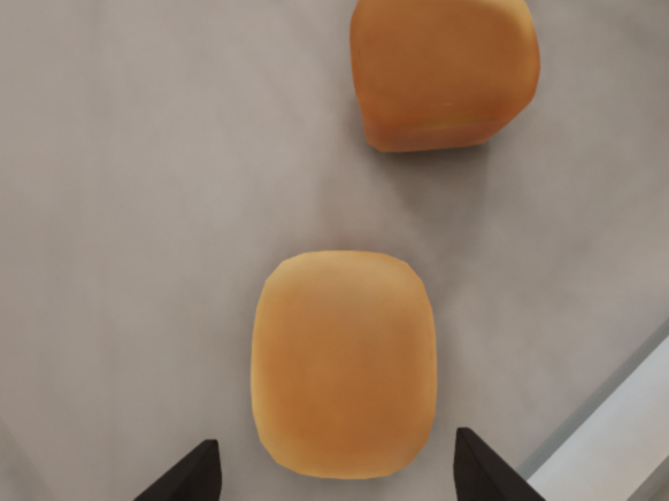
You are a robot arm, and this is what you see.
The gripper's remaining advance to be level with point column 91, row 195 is 3 in.
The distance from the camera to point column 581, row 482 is 5 in.
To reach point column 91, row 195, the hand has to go left.
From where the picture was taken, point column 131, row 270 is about 6 in away.
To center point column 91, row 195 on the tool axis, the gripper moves 4 in left and 2 in up.
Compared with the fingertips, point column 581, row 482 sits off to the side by 3 in right.
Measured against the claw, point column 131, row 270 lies left.
